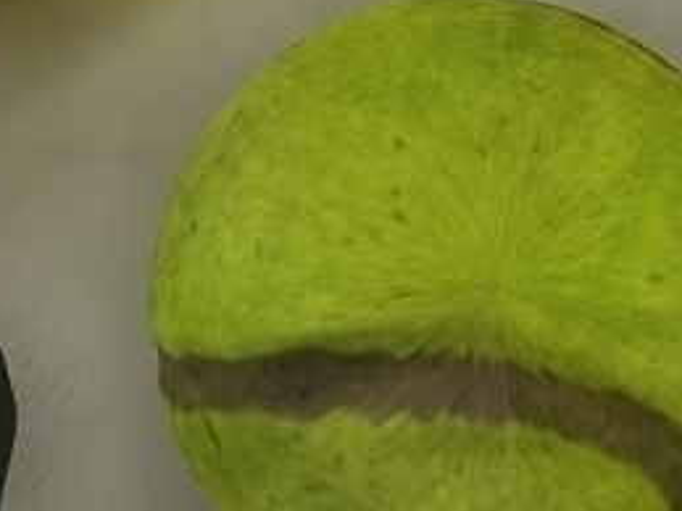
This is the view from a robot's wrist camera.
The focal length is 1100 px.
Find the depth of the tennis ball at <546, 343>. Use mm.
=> 80 millimetres
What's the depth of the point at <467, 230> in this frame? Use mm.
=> 81 millimetres
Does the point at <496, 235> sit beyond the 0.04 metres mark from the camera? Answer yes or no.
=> yes
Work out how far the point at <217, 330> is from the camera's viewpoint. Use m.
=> 0.089 metres
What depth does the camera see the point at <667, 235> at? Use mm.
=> 83 millimetres
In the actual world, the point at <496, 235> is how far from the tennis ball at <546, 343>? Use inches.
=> 0.3 inches
